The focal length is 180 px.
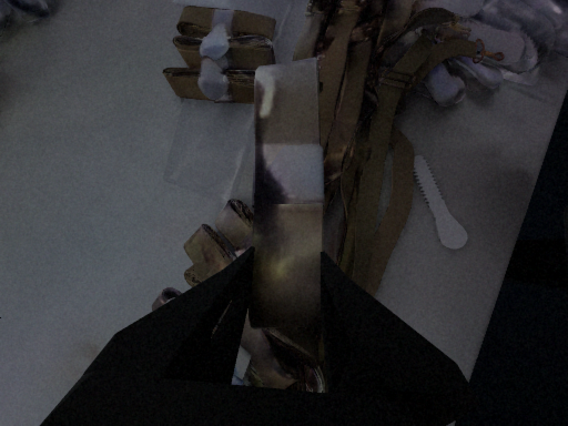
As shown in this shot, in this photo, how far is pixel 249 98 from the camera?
344mm

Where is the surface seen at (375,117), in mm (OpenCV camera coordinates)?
(165, -173, 328)

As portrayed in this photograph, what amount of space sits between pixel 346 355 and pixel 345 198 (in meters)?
0.22

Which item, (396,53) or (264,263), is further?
(396,53)

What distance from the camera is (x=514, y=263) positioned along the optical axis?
1.476 feet

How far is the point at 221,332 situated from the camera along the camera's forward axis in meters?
0.09

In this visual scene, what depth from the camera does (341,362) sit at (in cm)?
8.2

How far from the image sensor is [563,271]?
0.37m

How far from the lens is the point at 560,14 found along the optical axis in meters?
0.36

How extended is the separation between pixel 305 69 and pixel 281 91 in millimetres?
25

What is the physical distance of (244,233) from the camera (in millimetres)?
264

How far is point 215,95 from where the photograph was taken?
0.31 m

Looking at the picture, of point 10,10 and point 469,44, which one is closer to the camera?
point 469,44

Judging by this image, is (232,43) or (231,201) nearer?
(231,201)

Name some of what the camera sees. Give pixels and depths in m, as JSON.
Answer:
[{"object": "beige strap", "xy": [366, 234], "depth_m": 0.300}, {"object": "wrapped strap", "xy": [279, 90], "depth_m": 0.126}, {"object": "flat serrated strip", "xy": [432, 191], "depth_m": 0.328}, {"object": "flat clear plastic bag", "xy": [191, 163], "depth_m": 0.337}]

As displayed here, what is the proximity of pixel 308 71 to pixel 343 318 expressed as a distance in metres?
0.15

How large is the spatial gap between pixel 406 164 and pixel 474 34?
310mm

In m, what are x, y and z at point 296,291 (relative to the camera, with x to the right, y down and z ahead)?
(0.007, 0.045, 0.106)
